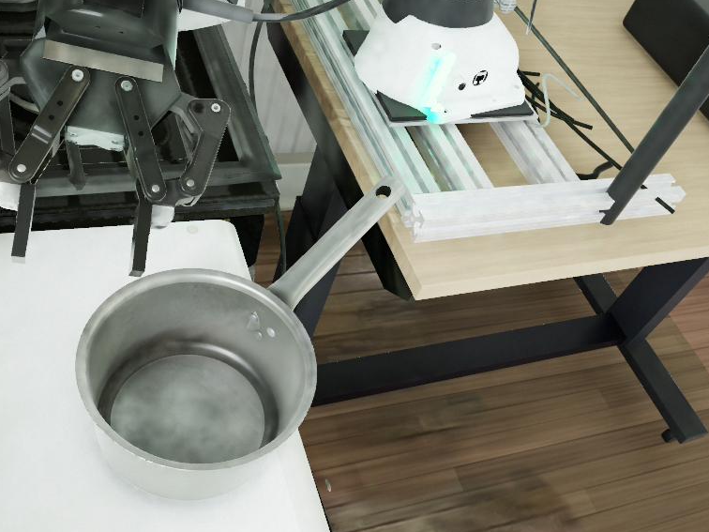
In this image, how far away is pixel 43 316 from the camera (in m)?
0.582

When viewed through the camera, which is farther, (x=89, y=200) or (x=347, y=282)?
(x=347, y=282)

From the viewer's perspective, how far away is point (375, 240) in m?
0.888

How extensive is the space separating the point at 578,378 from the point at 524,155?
3.561ft

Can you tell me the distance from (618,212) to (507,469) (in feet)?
3.003

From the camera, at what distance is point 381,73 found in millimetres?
892

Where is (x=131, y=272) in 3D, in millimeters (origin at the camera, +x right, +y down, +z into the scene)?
(-120, 4, 406)

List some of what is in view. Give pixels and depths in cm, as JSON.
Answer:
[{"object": "silver saucepan", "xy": [163, 418], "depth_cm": 54.8}, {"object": "stove grate", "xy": [218, 70], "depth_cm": 77.7}]

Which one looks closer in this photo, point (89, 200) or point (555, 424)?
point (89, 200)

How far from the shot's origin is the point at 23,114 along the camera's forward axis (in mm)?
748

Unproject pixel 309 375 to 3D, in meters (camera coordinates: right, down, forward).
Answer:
(-0.030, 0.074, 0.511)

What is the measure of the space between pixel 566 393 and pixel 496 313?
0.266m

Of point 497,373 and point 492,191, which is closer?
point 492,191

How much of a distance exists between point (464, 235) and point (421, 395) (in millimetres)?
952

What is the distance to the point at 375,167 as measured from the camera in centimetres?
88.4

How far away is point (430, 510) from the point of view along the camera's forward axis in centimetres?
156.0

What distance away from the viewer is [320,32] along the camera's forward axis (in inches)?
38.74

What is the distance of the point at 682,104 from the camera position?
0.798 m
